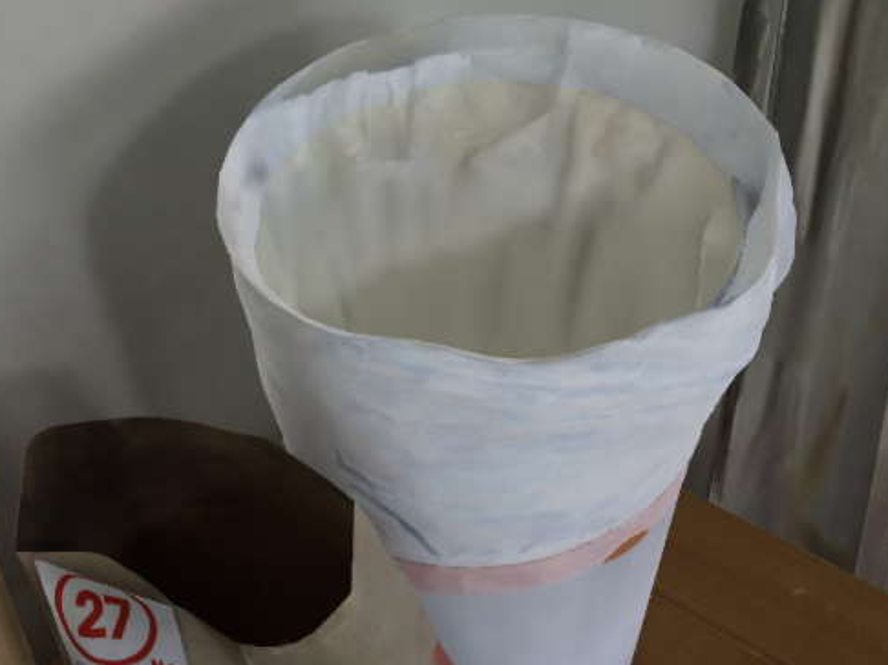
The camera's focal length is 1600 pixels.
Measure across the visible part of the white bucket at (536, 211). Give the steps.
Real span ≈ 21.9 cm
Edge pixels: (230, 260), (695, 446)
Span in pixels = √((695 - 230)² + (446 - 260)²) = 501 px
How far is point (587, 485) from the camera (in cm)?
68.1
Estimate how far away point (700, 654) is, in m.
0.896
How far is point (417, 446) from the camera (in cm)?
65.3
